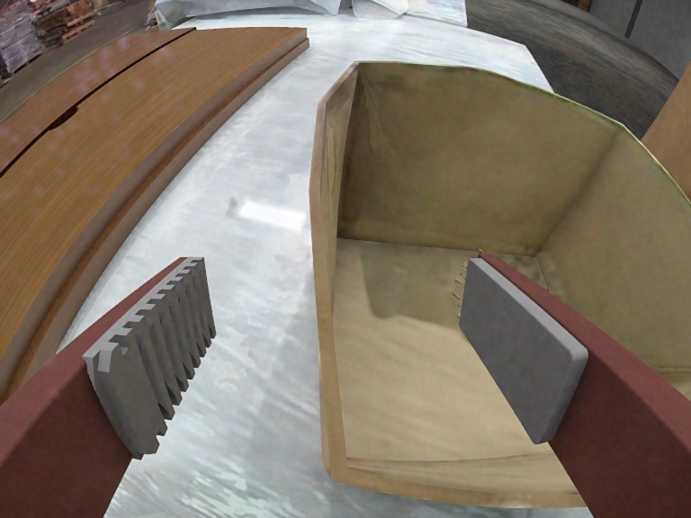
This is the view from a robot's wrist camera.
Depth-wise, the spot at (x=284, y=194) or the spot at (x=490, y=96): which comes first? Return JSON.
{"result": "spot at (x=490, y=96)"}

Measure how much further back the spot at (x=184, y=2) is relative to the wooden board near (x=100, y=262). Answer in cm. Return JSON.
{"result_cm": 58.0}

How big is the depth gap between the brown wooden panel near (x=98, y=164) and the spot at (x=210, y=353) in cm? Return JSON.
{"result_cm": 7.4}

